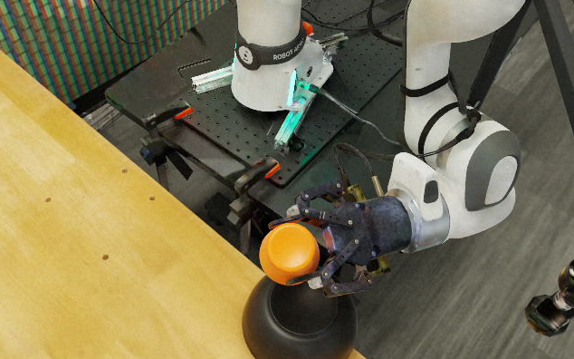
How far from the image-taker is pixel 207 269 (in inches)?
31.41

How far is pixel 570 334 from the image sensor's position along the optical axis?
1.542m

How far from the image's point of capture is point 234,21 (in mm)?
1234

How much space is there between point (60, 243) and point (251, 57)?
0.447 metres

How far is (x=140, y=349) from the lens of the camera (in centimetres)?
71.4

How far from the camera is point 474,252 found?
1706mm

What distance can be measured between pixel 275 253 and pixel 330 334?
173 millimetres

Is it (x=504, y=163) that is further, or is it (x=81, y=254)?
(x=81, y=254)

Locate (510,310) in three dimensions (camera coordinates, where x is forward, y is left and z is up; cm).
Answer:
(158.1, -69.2, -40.6)

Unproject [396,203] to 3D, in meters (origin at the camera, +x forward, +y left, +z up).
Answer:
(0.645, -0.138, -0.030)

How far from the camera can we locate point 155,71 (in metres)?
1.104

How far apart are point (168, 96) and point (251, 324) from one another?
0.549 metres

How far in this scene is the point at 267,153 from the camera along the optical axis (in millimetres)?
956

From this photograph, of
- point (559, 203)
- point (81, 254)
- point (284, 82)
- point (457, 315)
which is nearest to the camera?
point (81, 254)

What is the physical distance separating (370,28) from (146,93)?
55.1 cm

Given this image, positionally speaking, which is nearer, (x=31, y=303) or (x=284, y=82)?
(x=31, y=303)

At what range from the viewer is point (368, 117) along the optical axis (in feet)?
3.454
